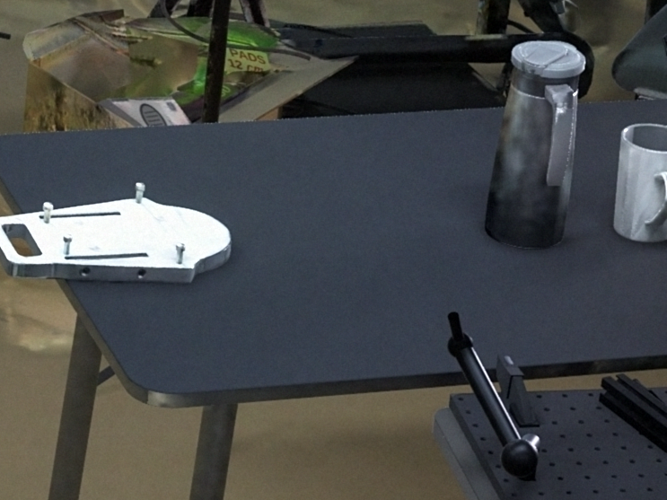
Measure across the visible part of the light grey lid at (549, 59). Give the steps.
Real size ≈ 8.8 cm
Edges: (511, 59), (585, 59)
Size in pixels = 585 - 511 = 74 px
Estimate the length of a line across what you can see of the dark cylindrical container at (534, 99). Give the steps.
Real size ≈ 9.3 cm
Edges: (495, 154), (572, 165)
Size in pixels = √((572 - 495)² + (165 - 154)²) = 78 px
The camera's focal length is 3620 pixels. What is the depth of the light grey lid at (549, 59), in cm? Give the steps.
Distance = focal length · real size / size in pixels = 3620 · 8.8 / 74 = 430.5 cm
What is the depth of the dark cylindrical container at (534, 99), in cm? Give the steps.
Distance = focal length · real size / size in pixels = 3620 · 9.3 / 78 = 431.6 cm
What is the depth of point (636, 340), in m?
4.14
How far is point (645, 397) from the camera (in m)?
3.96
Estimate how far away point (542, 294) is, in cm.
423.1
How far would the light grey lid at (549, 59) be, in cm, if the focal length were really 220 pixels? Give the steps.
Distance = focal length · real size / size in pixels = 220 · 8.8 / 74 = 26.2 cm
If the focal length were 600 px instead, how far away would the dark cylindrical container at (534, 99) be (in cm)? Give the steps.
Distance = focal length · real size / size in pixels = 600 · 9.3 / 78 = 71.5 cm
